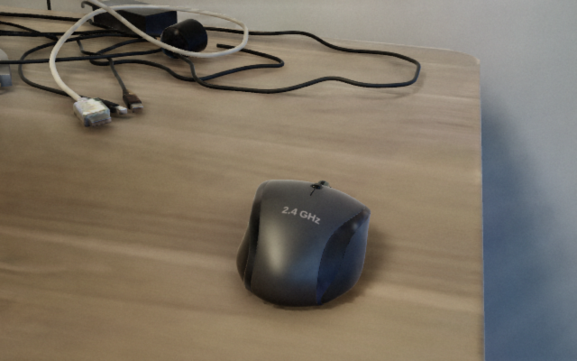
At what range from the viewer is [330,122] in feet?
1.883

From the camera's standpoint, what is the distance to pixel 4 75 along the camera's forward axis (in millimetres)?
617

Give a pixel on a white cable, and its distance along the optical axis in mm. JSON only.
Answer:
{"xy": [83, 109], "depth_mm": 542}

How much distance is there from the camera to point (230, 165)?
19.25 inches

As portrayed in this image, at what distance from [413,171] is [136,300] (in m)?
0.233

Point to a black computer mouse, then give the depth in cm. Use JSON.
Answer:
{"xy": [305, 246], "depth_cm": 33.8}

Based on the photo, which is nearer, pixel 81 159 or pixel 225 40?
pixel 81 159

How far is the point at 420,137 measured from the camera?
55.1cm

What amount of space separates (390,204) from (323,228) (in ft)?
0.363

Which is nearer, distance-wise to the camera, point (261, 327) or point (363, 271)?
point (261, 327)

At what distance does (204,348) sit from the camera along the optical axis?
311mm

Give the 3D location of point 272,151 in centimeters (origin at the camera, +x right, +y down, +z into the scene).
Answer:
(-1.2, -2.2, 51.5)

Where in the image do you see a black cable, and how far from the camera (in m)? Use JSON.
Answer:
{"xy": [333, 78], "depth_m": 0.634}

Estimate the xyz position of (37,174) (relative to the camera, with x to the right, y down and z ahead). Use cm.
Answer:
(-16.9, -0.4, 46.3)

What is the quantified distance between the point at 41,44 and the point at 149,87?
0.194 meters

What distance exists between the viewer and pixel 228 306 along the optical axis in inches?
13.39

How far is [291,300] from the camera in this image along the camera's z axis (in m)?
0.335

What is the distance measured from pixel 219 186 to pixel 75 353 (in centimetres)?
17.7

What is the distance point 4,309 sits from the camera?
0.331 metres
